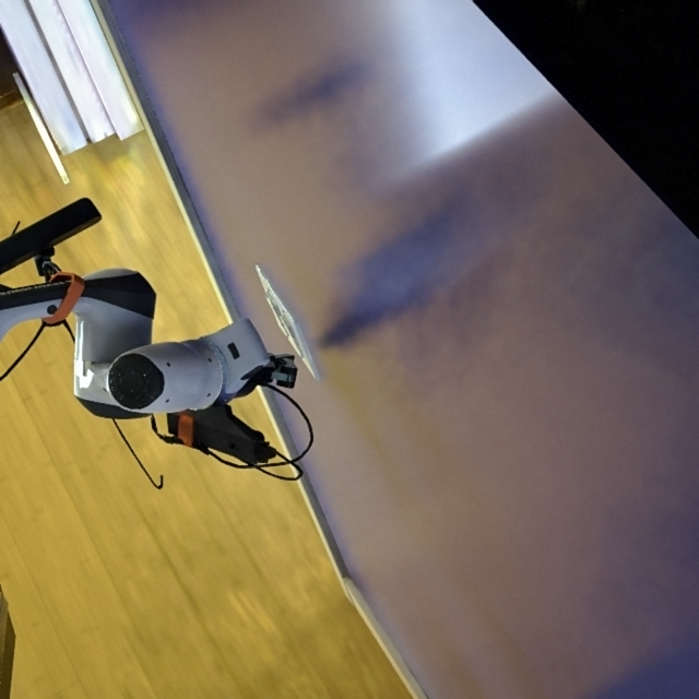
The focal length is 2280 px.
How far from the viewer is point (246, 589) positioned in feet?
14.059

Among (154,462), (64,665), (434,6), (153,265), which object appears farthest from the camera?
(153,265)

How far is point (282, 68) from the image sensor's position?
2.126 meters

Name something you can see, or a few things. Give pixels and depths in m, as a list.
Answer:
- switch plate [281,305]: 3.001 m

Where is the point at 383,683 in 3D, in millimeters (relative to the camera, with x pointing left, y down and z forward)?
(-61, 596, 4066)

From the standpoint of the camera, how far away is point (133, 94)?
128.74 inches

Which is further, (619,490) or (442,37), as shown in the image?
(619,490)

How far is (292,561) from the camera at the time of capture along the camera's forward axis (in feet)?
14.115

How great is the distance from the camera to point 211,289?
15.916 feet

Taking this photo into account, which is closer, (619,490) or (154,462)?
(619,490)

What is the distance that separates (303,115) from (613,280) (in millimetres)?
785

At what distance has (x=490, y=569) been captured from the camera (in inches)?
98.38

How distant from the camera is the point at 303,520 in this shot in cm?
436.4

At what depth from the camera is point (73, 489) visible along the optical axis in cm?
456.2

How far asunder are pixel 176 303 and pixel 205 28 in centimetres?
243.3

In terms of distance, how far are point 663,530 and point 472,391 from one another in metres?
0.451

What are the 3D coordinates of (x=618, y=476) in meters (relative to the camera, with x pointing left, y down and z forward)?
(-0.198, 0.094, 1.678)

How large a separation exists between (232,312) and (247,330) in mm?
756
